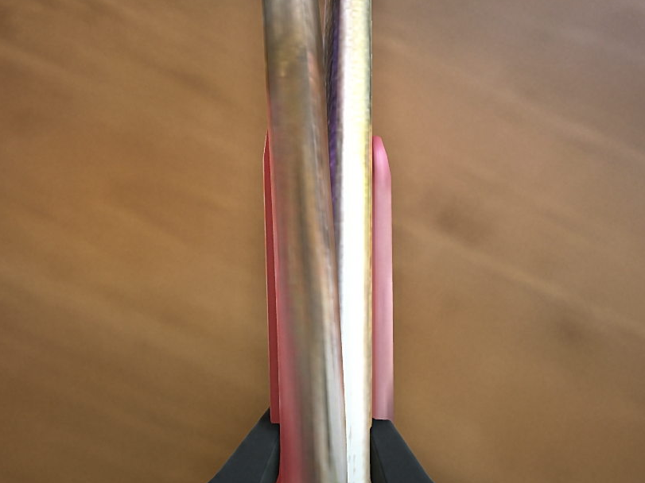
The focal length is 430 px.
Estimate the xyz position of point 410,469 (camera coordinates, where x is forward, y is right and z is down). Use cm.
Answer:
(7.0, 1.5, 3.7)

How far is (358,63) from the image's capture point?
100 millimetres

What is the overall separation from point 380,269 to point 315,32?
0.056 metres

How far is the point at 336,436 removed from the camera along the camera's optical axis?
81 mm

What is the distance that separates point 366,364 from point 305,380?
0.013 metres

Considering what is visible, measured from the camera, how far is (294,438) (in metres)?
0.082

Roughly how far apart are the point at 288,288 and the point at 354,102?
0.046 metres

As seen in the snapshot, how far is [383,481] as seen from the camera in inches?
2.70

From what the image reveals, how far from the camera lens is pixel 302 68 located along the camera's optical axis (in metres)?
0.092

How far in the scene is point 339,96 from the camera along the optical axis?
0.098m

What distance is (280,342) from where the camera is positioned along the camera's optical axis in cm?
8.5

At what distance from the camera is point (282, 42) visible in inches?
3.66

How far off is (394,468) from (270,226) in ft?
0.171

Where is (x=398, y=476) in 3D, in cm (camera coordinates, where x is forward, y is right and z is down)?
(6.8, 1.2, 3.7)

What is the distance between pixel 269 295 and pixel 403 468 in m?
0.041

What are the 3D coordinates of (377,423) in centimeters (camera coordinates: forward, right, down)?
(8.7, 1.1, 3.7)

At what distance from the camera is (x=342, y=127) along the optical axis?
9.6 cm

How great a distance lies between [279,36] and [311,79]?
0.48 inches
